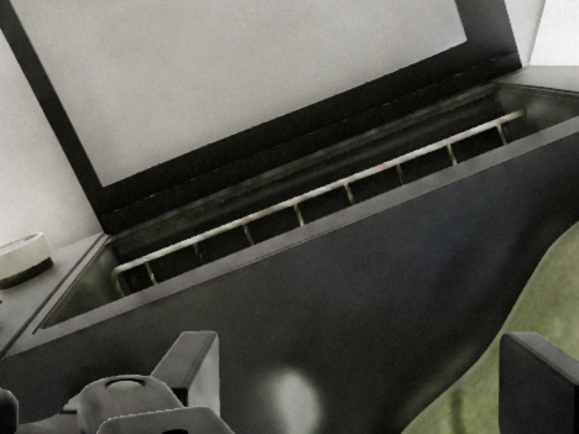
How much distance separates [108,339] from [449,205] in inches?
5.34

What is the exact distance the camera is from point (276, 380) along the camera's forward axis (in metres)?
0.251

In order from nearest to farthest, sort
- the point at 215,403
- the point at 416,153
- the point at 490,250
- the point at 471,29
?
1. the point at 215,403
2. the point at 490,250
3. the point at 416,153
4. the point at 471,29

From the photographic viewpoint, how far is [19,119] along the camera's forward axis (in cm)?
43.9

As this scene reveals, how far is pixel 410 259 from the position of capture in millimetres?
244

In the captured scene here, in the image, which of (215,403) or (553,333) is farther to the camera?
(553,333)

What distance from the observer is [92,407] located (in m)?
0.080

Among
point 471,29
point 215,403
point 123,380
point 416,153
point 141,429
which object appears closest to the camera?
point 141,429

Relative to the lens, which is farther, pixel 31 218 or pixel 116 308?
pixel 31 218

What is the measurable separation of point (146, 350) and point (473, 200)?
0.133m

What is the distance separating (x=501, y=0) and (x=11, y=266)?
32.1cm

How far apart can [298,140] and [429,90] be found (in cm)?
8.5

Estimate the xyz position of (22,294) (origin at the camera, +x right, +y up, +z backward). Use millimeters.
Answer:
(-136, -40, -342)

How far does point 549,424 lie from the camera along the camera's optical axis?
4.13 inches

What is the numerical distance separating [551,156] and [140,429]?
0.687ft

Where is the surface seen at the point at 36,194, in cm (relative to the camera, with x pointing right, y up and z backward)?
(-16.8, 1.5, -44.6)

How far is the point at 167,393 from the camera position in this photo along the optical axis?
0.279ft

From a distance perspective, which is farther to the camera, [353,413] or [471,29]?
[471,29]

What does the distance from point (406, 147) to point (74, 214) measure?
0.729 ft

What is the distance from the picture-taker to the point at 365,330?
9.75 inches

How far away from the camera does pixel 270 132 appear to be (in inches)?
16.32

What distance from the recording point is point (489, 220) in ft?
0.791

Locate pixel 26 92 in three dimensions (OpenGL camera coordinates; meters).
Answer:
(-0.170, 0.081, -0.437)
